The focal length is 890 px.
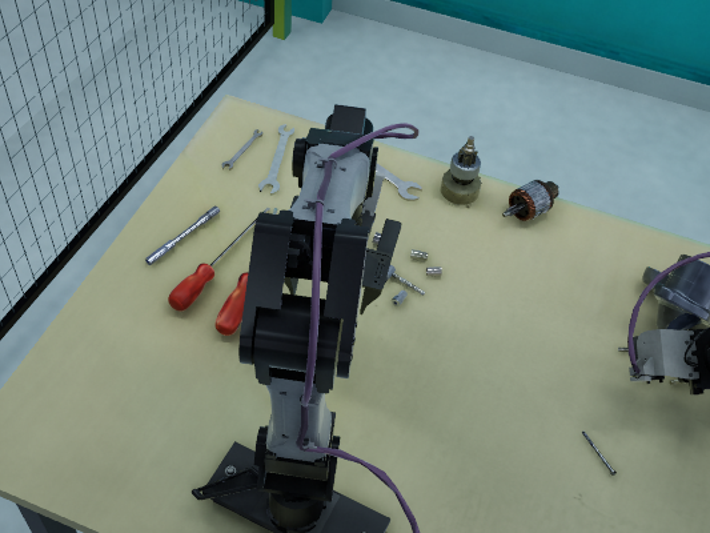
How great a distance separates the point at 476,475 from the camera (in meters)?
1.095

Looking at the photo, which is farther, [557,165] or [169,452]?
[557,165]

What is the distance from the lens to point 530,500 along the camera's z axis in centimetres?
107.8

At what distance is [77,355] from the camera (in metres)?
1.165

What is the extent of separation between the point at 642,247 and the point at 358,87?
4.980 feet

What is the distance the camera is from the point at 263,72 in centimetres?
272.8

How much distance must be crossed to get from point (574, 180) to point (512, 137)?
22.9 centimetres

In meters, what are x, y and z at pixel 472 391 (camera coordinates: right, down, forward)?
(0.154, 0.163, 1.170)

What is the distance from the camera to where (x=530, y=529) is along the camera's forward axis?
1.055m

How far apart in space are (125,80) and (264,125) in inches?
53.39

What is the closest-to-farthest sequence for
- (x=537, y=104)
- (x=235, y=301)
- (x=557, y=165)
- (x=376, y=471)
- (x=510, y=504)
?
1. (x=376, y=471)
2. (x=510, y=504)
3. (x=235, y=301)
4. (x=557, y=165)
5. (x=537, y=104)

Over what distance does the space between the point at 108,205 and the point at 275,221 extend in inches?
64.01

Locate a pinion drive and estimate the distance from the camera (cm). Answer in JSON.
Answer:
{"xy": [461, 185], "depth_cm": 136.7}

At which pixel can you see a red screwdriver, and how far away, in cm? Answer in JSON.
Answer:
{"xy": [183, 295], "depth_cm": 119.9}

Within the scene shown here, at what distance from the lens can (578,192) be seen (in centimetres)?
248.6

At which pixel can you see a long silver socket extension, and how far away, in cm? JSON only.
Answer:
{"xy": [149, 260], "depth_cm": 125.7}

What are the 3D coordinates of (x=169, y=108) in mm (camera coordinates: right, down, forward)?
(-542, -462, 2599)

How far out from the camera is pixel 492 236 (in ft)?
4.406

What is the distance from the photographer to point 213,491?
3.385 feet

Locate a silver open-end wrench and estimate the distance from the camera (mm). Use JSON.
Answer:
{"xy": [410, 184], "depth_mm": 1393}

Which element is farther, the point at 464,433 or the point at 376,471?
the point at 464,433
